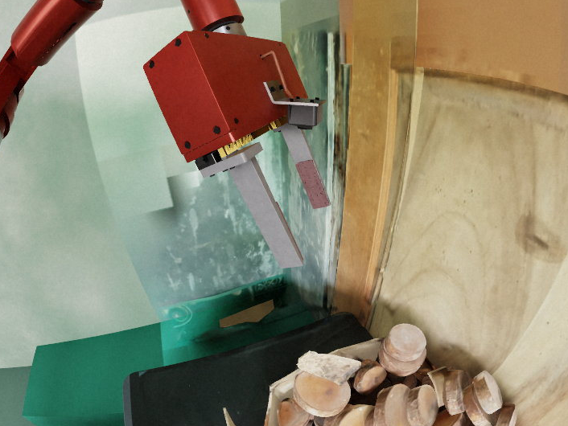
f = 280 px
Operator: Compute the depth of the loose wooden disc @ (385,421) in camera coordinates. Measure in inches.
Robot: 10.1 in.
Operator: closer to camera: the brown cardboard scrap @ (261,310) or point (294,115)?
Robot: Point (294,115).
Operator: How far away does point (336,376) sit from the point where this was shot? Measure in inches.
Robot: 13.7 in.
